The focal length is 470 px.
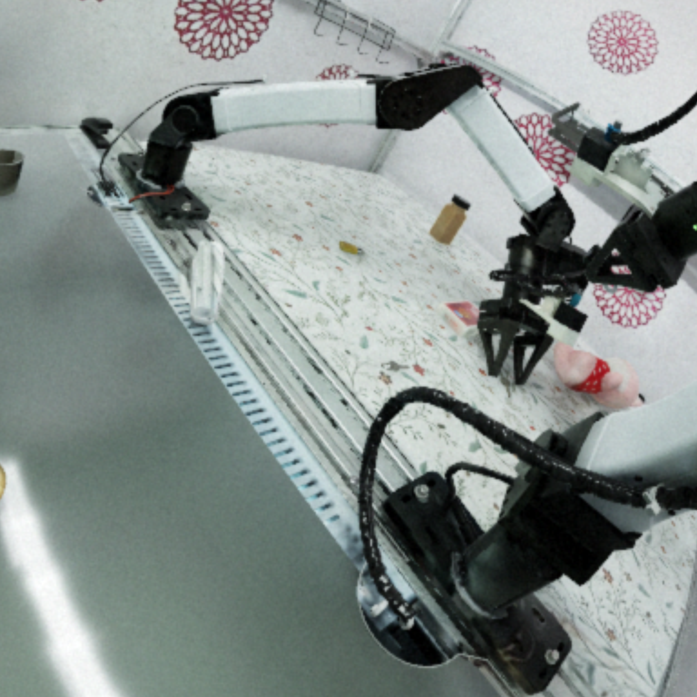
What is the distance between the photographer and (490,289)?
916 mm

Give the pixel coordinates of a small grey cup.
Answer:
[8,173]

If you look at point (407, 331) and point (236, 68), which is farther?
point (236, 68)

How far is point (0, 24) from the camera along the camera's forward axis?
1.582 ft

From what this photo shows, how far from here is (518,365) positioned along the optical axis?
2.143 feet

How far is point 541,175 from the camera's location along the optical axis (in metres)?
0.551

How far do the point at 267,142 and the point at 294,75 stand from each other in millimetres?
175

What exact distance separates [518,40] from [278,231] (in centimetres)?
84.3

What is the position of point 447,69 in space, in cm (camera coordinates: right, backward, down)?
(11.7, -46.7, -31.6)

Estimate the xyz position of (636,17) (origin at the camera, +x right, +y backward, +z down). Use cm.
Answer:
(65.7, -74.5, -74.8)

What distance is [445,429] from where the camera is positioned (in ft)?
1.610

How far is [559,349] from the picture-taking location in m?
0.738

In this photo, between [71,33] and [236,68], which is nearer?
[71,33]

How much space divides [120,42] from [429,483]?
33.48 inches

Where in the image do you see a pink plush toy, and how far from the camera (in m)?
(608, 389), 0.700 m

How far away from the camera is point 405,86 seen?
481 millimetres

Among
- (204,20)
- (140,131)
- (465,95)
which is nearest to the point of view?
(465,95)

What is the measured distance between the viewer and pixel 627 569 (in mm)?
453

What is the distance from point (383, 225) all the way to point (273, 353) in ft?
1.743
